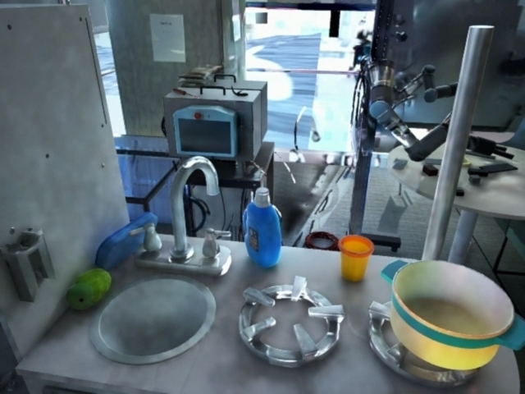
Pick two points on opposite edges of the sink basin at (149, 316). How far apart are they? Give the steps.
Physical size ≈ 16.5 cm
Opposite edges: (91, 340), (214, 299)
Size in pixels = √((214 - 91)² + (340 - 299)²) = 130 px
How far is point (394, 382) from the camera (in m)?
0.439
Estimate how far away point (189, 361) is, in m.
0.465
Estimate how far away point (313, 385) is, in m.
0.436
